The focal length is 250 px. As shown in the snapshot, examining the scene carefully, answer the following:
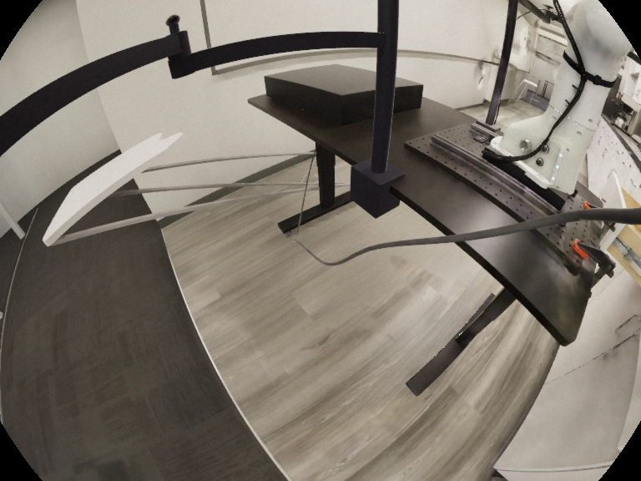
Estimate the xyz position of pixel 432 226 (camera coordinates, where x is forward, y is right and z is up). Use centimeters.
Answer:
(139.6, 66.3, 8.1)

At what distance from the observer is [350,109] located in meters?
0.60

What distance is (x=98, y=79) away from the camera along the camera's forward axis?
121mm

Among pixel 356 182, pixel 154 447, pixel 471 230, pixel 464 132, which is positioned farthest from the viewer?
pixel 154 447

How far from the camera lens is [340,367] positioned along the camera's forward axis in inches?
35.41

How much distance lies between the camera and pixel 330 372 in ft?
2.91

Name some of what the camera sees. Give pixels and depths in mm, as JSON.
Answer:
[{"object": "black desk", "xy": [416, 149], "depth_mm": 502}]

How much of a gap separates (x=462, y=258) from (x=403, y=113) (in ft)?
2.92

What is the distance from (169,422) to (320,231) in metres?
1.21

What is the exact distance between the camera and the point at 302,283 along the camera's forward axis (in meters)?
1.17

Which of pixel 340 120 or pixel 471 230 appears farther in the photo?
pixel 340 120

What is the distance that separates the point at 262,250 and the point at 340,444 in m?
0.99

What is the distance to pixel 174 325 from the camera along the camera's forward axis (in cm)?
101.8

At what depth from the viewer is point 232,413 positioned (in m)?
0.77

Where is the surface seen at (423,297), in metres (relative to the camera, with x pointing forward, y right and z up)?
(1.090, 0.479, -0.265)

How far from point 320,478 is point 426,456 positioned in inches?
15.39

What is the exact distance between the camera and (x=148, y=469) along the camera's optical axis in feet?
1.78

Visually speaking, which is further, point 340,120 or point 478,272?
point 478,272
